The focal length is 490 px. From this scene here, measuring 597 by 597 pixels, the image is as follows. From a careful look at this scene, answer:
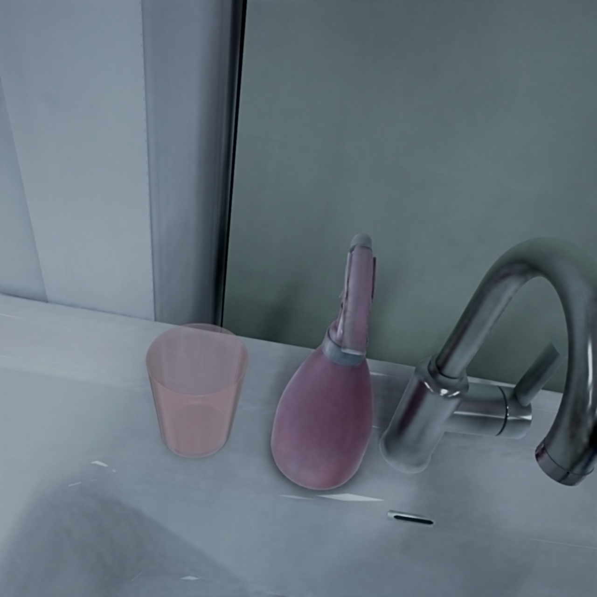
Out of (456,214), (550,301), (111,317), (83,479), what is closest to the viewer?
(83,479)

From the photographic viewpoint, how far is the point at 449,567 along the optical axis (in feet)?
1.44

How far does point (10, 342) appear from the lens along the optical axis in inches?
18.46

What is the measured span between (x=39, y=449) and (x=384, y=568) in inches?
12.55

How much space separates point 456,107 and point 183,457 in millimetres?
392

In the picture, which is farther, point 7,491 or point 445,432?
point 445,432

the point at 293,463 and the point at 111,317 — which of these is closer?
the point at 293,463

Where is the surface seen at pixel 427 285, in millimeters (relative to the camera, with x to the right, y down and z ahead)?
(146, -15, 553)

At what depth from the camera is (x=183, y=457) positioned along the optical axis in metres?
0.43

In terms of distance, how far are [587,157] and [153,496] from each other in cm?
49.2

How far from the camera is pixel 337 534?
430 millimetres

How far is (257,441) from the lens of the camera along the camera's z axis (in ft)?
1.46

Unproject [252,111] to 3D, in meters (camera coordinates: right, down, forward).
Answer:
(-0.044, -0.179, 0.469)

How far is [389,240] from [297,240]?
3.93 inches

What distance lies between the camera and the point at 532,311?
55.2 centimetres

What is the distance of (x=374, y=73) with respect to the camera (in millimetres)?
434

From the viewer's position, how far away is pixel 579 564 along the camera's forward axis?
42.6cm
